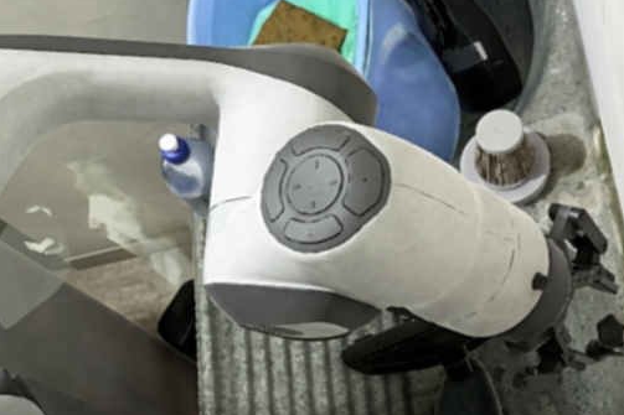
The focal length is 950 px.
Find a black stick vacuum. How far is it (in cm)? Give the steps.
Position in the image: (438, 17)
Edge pixels: (439, 59), (498, 28)
Size in pixels = sqrt((498 - 439)^2 + (59 - 28)^2) = 67 px
True size: about 8.2 cm
Distance = focal length * true size / size in pixels = 950 * 8.2 / 67 = 116.3 cm
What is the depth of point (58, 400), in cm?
121.5
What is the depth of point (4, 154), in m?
0.515
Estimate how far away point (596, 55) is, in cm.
98.9
